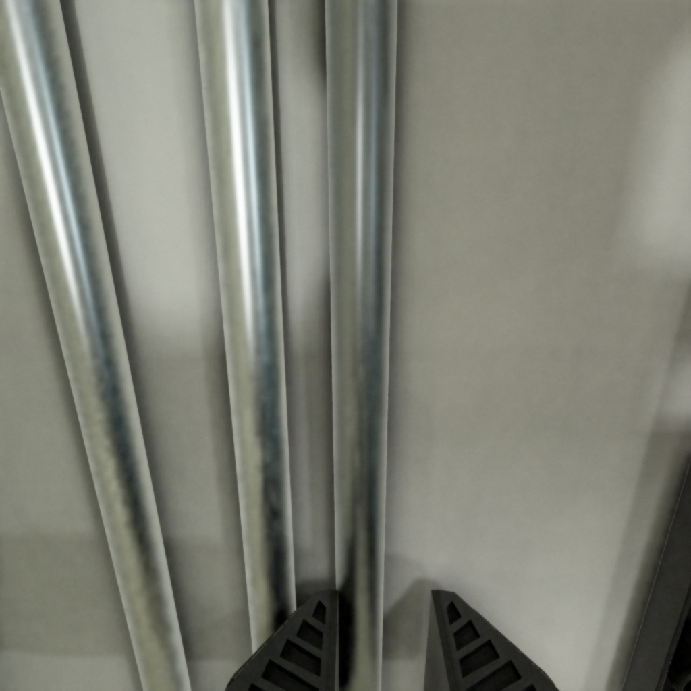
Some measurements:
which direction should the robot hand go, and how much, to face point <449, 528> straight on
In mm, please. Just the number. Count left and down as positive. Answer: [-12, -22]
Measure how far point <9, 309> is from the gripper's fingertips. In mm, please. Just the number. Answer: 90
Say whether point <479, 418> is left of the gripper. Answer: No.
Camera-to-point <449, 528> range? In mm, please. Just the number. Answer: 112
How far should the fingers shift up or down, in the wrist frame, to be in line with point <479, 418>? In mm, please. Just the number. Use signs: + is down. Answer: -47
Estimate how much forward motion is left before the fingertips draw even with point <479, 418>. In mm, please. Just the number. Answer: 7
